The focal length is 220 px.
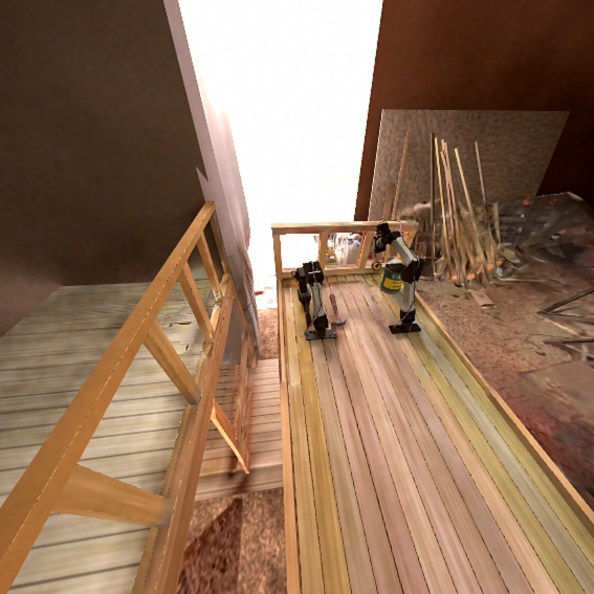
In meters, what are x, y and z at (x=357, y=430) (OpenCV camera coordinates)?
(0.287, 0.623, 0.939)

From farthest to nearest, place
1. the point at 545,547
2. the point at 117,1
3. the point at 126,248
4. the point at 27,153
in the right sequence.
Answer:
1. the point at 126,248
2. the point at 27,153
3. the point at 117,1
4. the point at 545,547

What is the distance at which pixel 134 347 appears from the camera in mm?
622

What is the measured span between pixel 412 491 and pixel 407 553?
0.577ft

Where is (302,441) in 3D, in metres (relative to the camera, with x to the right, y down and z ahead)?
(0.033, 0.648, 0.913)

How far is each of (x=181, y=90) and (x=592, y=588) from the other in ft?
8.34

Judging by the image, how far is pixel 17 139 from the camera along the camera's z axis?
1.33 m

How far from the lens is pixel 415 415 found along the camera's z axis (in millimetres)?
978

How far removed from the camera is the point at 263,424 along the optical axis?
2029mm

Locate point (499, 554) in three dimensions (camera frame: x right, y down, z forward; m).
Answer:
(0.679, 0.867, 0.618)

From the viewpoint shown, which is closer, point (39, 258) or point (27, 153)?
point (27, 153)

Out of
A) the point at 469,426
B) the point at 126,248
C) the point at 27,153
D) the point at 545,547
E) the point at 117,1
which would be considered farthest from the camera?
the point at 126,248

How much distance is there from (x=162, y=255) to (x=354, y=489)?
1896 mm

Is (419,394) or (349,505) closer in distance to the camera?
(349,505)

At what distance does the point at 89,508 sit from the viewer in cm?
44.0

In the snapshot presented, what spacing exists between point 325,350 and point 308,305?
38.5 cm

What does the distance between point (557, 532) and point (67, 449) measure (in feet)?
4.82

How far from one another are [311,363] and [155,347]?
0.77 m

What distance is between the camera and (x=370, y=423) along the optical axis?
0.96m

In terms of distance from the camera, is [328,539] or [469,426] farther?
[469,426]

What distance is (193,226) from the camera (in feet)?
3.99

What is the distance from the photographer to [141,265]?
1.82 m

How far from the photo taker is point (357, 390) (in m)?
1.09
